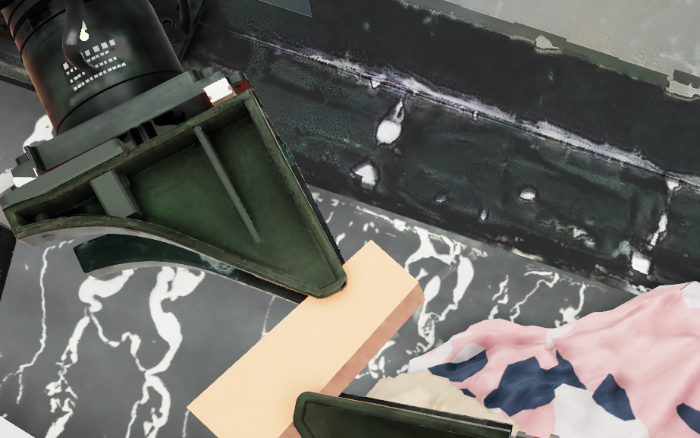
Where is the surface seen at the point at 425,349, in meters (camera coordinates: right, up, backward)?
(0.042, -0.073, -0.784)

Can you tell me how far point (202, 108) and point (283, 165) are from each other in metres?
0.078

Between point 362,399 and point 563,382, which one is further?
point 563,382

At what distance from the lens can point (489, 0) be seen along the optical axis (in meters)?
0.856

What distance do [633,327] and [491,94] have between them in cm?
16.5

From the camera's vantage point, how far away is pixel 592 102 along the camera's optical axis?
2.736ft

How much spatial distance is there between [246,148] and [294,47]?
332mm

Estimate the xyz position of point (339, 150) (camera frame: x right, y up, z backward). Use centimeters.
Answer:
(-0.6, 4.0, -82.8)

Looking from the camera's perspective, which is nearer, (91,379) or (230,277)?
(230,277)

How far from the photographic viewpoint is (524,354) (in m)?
0.774

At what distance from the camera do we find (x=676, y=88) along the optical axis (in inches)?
32.93

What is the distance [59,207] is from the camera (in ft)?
1.709

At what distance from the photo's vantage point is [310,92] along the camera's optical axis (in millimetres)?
840

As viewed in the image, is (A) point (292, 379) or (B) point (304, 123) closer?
(A) point (292, 379)

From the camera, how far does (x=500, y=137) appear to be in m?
0.830

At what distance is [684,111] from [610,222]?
0.276 feet

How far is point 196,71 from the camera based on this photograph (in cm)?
53.4
